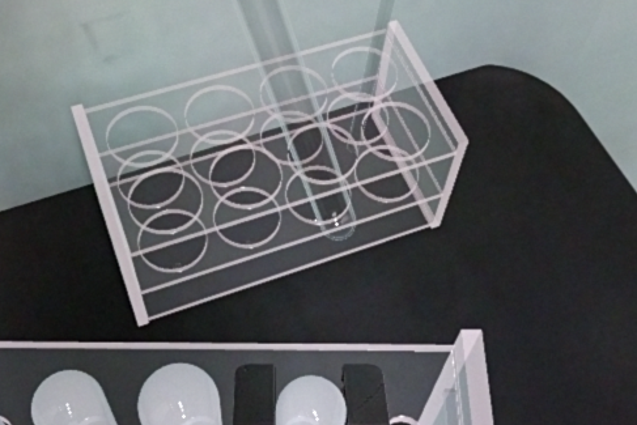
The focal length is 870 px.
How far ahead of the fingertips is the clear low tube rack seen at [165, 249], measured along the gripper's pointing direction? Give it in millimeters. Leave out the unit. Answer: 219
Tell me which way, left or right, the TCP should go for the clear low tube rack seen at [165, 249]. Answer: left
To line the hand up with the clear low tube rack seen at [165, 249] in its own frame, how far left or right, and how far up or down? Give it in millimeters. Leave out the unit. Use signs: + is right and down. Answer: (-63, 98)
